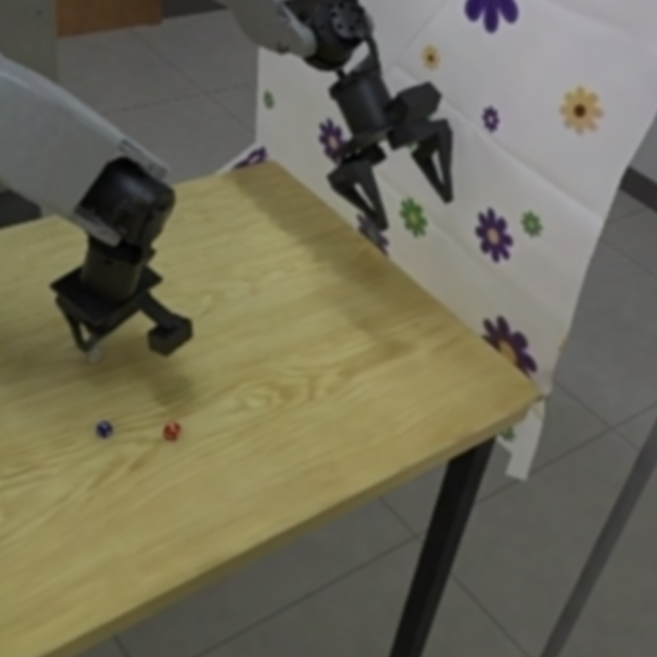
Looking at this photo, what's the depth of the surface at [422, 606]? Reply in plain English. The depth is 137.5cm.
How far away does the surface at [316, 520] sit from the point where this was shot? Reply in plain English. 95.8cm, roughly.
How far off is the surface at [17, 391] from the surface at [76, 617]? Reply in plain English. I'd say 29.2cm.
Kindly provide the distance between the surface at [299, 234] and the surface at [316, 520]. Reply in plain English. My estimate is 48.9cm.
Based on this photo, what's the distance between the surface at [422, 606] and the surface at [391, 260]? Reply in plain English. I get 49.8cm.
